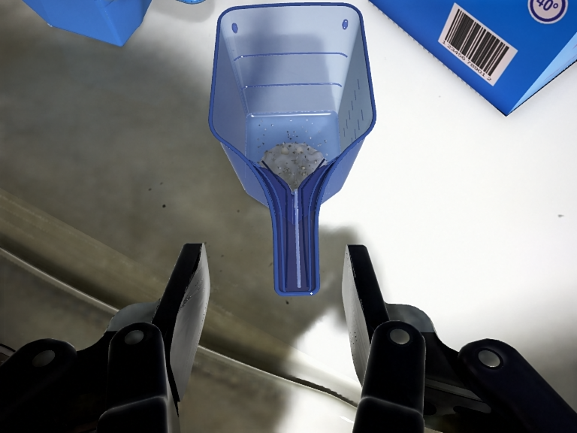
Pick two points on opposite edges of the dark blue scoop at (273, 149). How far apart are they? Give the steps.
Actual size ≈ 5.6 cm
Opposite edges: (223, 149), (360, 149)
Apparent size = 360 - 223 = 137 px
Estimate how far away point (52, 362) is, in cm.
8.6
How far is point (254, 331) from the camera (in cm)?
20.3
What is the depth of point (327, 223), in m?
0.212
